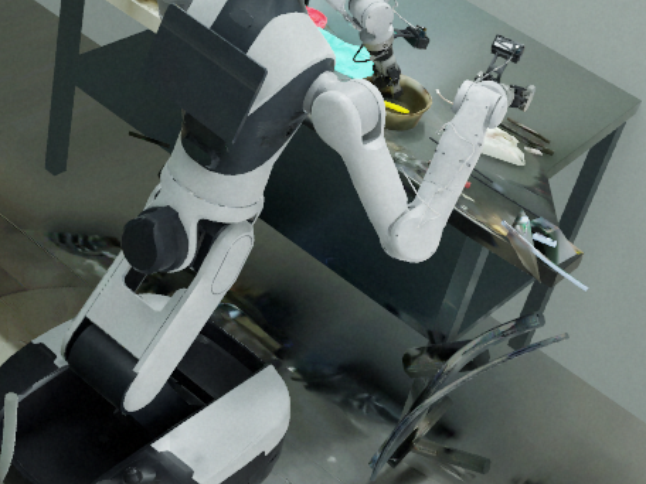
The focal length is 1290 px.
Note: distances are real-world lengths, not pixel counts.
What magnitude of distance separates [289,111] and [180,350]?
0.659 meters

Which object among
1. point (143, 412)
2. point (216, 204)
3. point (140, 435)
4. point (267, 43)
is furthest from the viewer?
point (140, 435)

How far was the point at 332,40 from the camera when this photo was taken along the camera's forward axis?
11.097ft

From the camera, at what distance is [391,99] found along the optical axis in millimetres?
3244

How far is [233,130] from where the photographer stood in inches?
100.41

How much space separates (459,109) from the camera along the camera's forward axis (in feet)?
8.691

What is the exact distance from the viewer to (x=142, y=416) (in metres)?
3.029

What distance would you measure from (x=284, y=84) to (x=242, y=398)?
922 millimetres

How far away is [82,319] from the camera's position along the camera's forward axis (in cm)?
295.6

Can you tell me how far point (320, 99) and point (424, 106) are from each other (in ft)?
2.146

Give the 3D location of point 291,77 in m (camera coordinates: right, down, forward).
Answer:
(-0.064, -0.329, 2.564)

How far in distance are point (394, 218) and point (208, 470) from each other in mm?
799

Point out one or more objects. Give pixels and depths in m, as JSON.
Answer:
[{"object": "dark angular block", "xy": [540, 237], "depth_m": 2.820}]

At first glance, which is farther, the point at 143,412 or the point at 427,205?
the point at 143,412

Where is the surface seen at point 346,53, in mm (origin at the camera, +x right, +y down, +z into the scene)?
(61, -494, 3356)

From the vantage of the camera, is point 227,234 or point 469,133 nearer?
point 469,133

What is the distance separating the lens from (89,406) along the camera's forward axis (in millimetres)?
3252

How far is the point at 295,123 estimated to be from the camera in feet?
8.895
